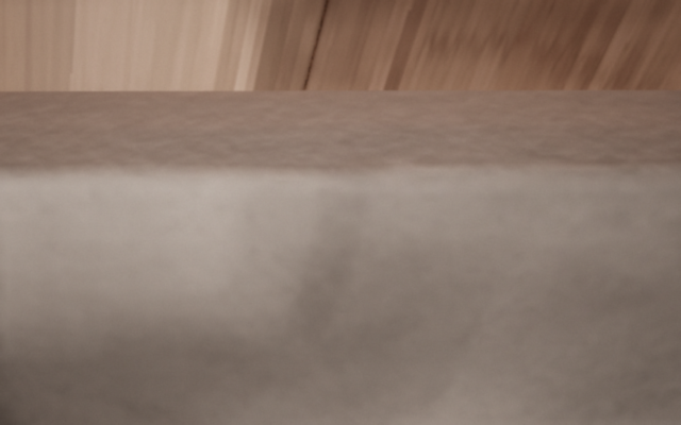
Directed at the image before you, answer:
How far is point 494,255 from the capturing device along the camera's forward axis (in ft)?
0.230

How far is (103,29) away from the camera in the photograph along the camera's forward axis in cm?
18.4

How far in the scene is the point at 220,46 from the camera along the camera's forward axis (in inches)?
7.36

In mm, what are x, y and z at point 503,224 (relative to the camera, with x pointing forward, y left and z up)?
(68, -15, -1)

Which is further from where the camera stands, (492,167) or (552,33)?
(552,33)

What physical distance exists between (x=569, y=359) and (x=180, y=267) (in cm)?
4.2

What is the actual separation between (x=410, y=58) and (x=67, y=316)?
13.3cm

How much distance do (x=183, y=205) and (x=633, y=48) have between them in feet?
0.512

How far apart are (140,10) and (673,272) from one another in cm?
14.7

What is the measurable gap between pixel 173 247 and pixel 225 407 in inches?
0.92

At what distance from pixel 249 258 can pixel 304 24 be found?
0.409 ft

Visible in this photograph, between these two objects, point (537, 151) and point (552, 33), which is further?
point (552, 33)

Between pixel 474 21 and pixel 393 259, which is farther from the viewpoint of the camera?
pixel 474 21

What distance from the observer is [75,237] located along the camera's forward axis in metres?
0.069

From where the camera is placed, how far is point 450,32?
18.5cm

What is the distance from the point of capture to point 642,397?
3.24 inches

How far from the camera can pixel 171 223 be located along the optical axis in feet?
0.223

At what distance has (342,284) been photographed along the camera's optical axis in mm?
72

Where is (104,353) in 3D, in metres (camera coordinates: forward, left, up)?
(0.078, 0.025, -0.015)

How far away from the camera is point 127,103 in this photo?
0.250 feet

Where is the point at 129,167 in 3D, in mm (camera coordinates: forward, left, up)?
(66, 19, 4)
